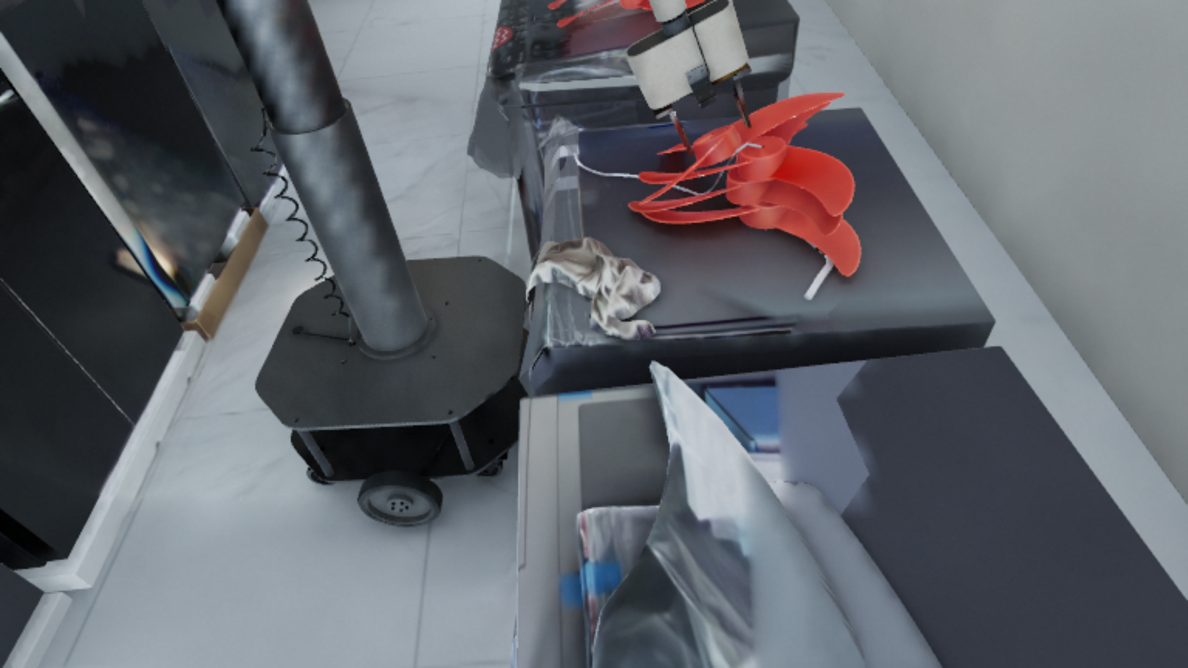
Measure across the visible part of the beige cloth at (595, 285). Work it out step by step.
Real span: about 17.6 cm
Endpoints: (536, 264), (648, 304)
Span in pixels = sqrt((648 - 536)^2 + (304 - 264)^2) = 119 px
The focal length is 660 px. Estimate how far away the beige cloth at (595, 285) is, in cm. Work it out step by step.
Depth = focal length * real span / span in pixels = 660 * 17.6 / 119 = 97.6 cm
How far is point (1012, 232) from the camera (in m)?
2.193
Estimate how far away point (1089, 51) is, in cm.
178.8
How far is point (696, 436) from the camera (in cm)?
68.0
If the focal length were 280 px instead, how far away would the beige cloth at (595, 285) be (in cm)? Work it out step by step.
Depth = focal length * real span / span in pixels = 280 * 17.6 / 119 = 41.4 cm
